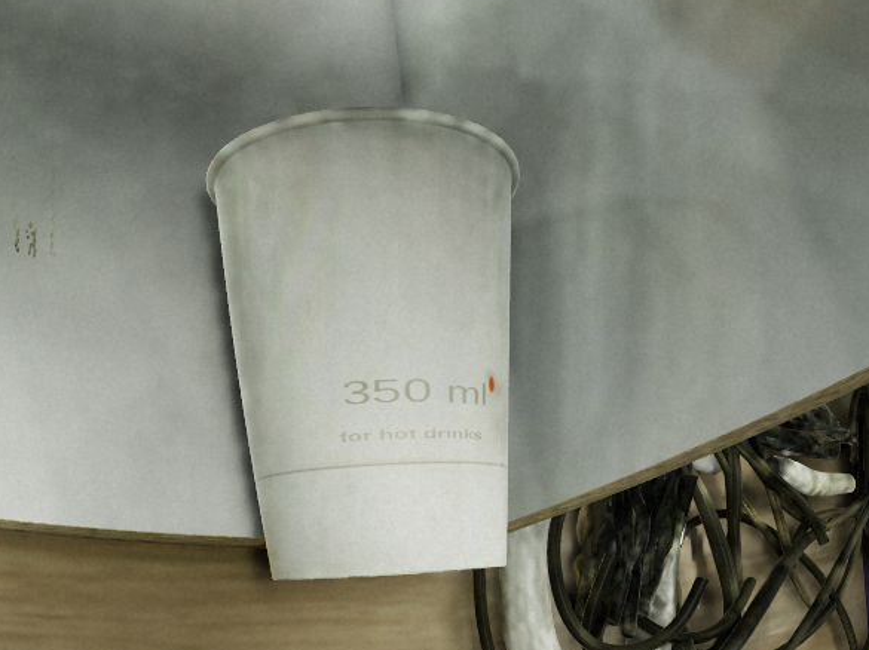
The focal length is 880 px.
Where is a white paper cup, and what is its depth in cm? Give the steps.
Location: (363, 463)
Edge pixels: (359, 106), (385, 575)
Size in pixels = sqrt((385 - 359)^2 + (575 - 106)^2) = 470 px
True size ≈ 10.9 cm
Depth = focal length * true size / size in pixels = 880 * 10.9 / 470 = 20.4 cm
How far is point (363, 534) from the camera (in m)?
0.182
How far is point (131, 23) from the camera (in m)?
0.282
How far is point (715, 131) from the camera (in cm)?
21.7
